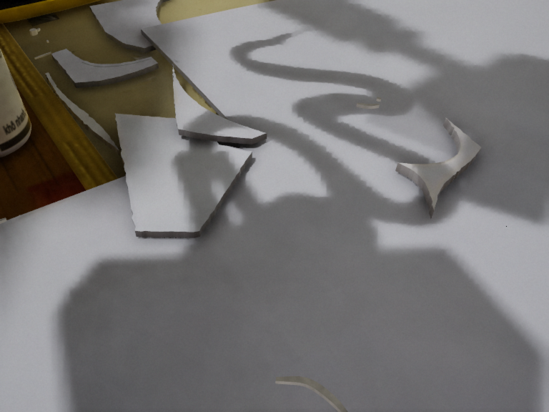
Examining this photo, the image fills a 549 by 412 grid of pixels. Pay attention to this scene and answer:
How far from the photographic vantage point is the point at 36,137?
0.322m

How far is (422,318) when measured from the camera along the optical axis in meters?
0.231

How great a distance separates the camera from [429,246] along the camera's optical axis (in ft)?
0.864

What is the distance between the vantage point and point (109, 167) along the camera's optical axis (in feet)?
0.996

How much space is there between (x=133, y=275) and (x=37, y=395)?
6.5 centimetres

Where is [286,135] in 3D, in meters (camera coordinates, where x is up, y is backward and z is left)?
(0.046, -0.324, -0.008)

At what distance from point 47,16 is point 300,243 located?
13.69 inches

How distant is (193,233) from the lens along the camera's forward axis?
25.4 centimetres

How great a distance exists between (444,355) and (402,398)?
30 mm

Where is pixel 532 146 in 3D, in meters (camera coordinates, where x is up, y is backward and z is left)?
(0.040, -0.331, -0.171)

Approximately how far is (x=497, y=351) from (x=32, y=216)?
0.784 feet

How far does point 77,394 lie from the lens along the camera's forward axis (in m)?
0.198

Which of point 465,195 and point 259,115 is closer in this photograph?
point 465,195

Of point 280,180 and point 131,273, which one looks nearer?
point 131,273

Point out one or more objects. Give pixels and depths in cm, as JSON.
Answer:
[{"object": "white foam offcut", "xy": [196, 172], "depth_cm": 28.6}, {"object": "curved foam wedge", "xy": [188, 109], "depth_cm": 32.2}, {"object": "white curved foam scrap", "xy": [76, 69], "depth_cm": 37.9}, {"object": "long foam paring", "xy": [87, 123], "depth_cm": 33.0}]

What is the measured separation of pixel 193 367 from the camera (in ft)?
0.682

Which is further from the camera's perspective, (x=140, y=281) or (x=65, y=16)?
(x=65, y=16)

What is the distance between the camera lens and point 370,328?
225mm
